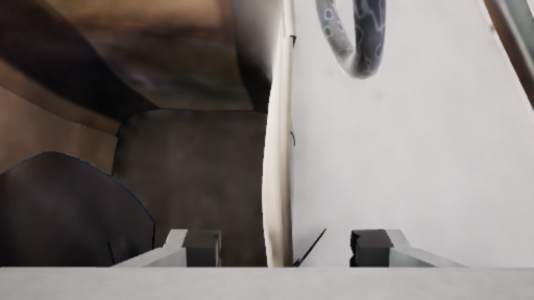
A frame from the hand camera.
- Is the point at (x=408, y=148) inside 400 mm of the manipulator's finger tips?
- Yes.
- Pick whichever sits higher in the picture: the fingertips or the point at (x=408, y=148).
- The point at (x=408, y=148).
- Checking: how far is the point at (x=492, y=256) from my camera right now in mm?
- 368 mm.
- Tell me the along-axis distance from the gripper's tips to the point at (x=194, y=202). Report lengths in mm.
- 197 mm.
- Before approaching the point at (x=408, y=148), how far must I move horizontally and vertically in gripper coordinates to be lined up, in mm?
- 87 mm to the right, then 14 mm down.
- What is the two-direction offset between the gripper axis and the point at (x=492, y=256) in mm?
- 137 mm to the right, then 78 mm down.
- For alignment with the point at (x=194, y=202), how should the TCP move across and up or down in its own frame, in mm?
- 53 mm to the left, then 49 mm down.
